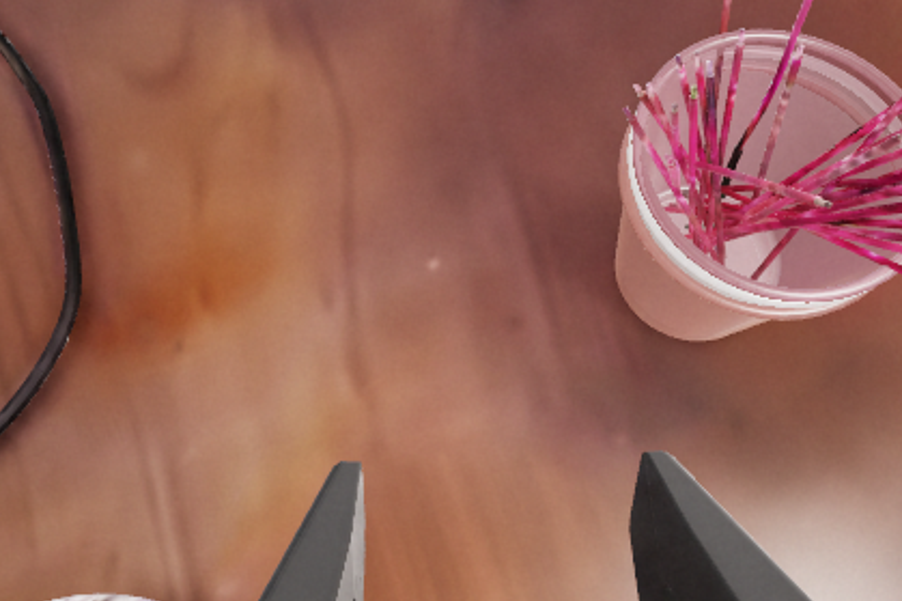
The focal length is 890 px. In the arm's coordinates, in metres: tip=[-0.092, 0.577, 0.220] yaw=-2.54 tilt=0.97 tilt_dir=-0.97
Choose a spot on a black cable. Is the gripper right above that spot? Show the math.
Black cable: at (20, 395)
Going straight down, the gripper lands at: (459, 548)
Offset right in the picture ≈ -0.121 m
Offset up in the picture ≈ 0.041 m
Picture right, in the arm's axes = (cos(yaw), sin(yaw)) = (cos(-2.54), sin(-2.54)) = (-0.824, -0.566)
Picture up, in the arm's axes = (-sin(yaw), cos(yaw)) = (0.566, -0.824)
Move = offset right × picture right + offset up × picture up = -0.121 × (-0.824, -0.566) + 0.041 × (0.566, -0.824) = (0.123, 0.035) m
New position = tip + move = (-0.092, 0.577) + (0.123, 0.035) = (0.031, 0.612) m
Length of the move = √(0.123² + 0.035²) = 0.128 m
Lined up (within 0.02 m)? 0.128 ≥ 0.02, so no
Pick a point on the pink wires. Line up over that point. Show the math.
Pink wires: at (722, 231)
Going straight down, the gripper lands at: (459, 548)
Offset right in the picture ≈ 0.067 m
Offset up in the picture ≈ 0.073 m
Picture right, in the arm's axes = (cos(yaw), sin(yaw)) = (cos(-2.54), sin(-2.54)) = (-0.824, -0.566)
Picture up, in the arm's axes = (-sin(yaw), cos(yaw)) = (0.566, -0.824)
Move = offset right × picture right + offset up × picture up = 0.067 × (-0.824, -0.566) + 0.073 × (0.566, -0.824) = (-0.014, -0.098) m
New position = tip + move = (-0.092, 0.577) + (-0.014, -0.098) = (-0.106, 0.479) m
Length of the move = √((-0.014)² + (-0.098)²) = 0.099 m
Lined up to begin with (within 0.02 m)? 0.099 ≥ 0.02, so no
